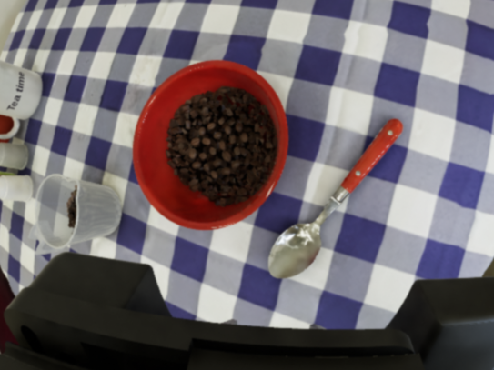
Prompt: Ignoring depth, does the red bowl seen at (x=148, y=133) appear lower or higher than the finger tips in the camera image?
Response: Higher.

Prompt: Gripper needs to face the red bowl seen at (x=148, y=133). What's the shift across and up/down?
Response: Left by 0.140 meters, up by 0.037 meters.

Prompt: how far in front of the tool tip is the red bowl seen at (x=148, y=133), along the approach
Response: 0.213 meters.

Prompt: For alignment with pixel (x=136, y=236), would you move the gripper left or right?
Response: Left.

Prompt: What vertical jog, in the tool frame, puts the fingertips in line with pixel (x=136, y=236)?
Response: Down by 0.091 meters.

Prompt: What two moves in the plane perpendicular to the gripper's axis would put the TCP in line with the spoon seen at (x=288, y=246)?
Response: Right by 0.008 meters, down by 0.068 meters.

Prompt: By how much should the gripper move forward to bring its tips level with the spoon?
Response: 0.164 meters.

